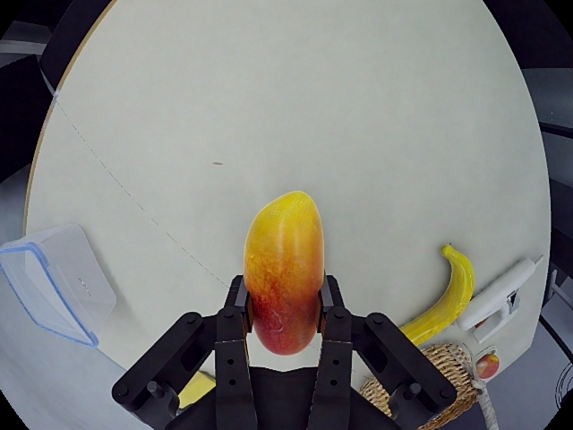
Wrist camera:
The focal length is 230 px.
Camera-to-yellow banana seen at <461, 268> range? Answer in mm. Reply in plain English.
I'd estimate 186 mm.

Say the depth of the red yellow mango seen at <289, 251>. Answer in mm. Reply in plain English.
That's 102 mm.

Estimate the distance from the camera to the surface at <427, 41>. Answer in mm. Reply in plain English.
126 mm or so.

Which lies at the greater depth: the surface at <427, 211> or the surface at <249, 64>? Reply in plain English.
The surface at <427, 211> is further.

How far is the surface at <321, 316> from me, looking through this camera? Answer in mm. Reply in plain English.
Its depth is about 111 mm.

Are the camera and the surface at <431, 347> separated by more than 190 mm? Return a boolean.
True

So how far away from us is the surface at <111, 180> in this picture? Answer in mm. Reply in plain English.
Its depth is about 173 mm.

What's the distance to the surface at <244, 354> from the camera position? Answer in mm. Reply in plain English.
75 mm, roughly.

